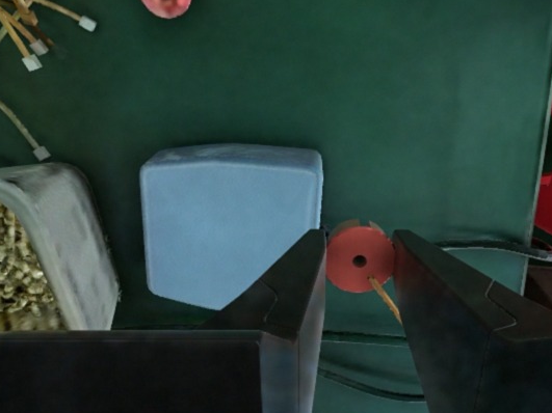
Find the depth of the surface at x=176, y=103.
Measured from the camera, the surface at x=176, y=103 is 20.1 cm away.

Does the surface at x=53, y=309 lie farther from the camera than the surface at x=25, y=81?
yes

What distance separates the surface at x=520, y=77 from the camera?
The depth of the surface at x=520, y=77 is 18.0 cm.

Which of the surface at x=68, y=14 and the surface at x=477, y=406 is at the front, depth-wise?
For the surface at x=68, y=14 versus the surface at x=477, y=406, closer to the camera is the surface at x=477, y=406.

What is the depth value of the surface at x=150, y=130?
The surface at x=150, y=130 is at a depth of 20.8 cm.

